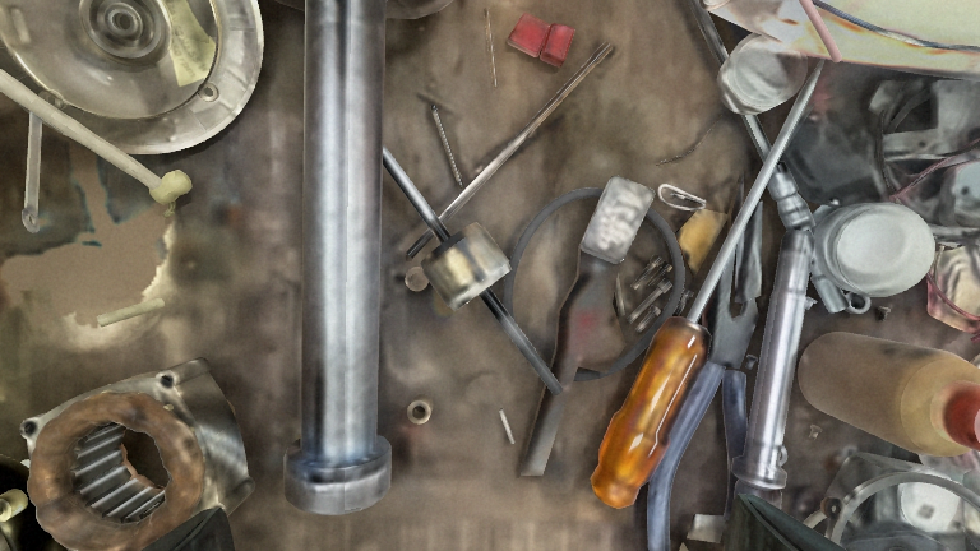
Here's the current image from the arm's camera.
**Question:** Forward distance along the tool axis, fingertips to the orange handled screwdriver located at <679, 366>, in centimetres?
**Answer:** 17

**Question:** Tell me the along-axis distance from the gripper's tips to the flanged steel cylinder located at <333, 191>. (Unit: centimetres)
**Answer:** 17

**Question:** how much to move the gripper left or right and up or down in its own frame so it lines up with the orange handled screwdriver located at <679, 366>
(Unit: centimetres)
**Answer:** right: 10 / down: 7

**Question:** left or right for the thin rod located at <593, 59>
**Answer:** right

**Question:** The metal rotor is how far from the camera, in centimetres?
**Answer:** 26

